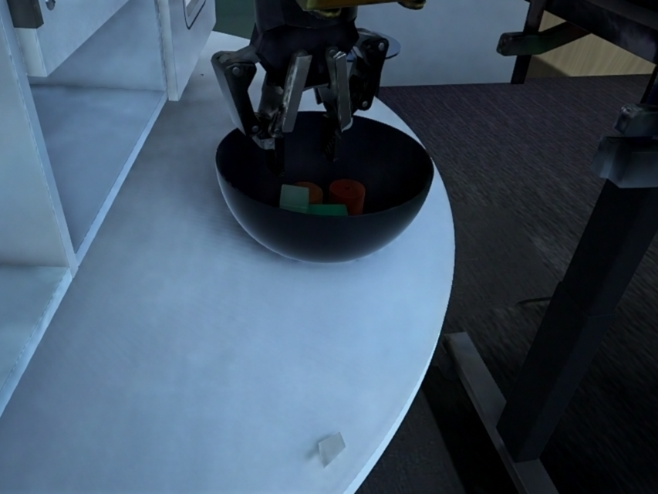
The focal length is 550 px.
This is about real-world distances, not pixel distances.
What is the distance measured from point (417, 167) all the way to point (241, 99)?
15.9cm

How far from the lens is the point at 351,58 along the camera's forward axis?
2.06 metres

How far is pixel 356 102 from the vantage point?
44.8cm

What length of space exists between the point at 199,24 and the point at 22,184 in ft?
1.26

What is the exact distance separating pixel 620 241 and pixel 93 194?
2.117 ft

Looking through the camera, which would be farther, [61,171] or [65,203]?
[61,171]

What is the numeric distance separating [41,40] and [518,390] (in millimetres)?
942

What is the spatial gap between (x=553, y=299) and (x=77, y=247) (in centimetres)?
74.6

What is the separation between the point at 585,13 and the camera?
55.4cm

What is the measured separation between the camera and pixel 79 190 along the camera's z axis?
35.1 cm

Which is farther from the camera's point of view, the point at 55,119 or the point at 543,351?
the point at 543,351

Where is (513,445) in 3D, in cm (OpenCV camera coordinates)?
(33.7, 36.3, 101.3)

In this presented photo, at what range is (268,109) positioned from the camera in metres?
0.41

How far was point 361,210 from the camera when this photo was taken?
470 millimetres

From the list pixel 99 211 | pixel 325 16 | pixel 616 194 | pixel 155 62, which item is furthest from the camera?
pixel 616 194

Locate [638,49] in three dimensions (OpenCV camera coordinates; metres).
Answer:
(0.272, -0.174, 0.491)

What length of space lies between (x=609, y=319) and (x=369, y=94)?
0.56 m

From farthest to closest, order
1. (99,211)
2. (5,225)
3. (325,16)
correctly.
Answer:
(99,211), (325,16), (5,225)

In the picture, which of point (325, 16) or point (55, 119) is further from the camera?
point (55, 119)

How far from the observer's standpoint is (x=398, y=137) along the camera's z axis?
1.563ft

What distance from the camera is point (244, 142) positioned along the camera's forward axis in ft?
1.54

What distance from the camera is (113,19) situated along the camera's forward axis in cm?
44.9

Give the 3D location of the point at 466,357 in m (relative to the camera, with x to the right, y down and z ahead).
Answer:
(0.301, 0.243, 1.214)
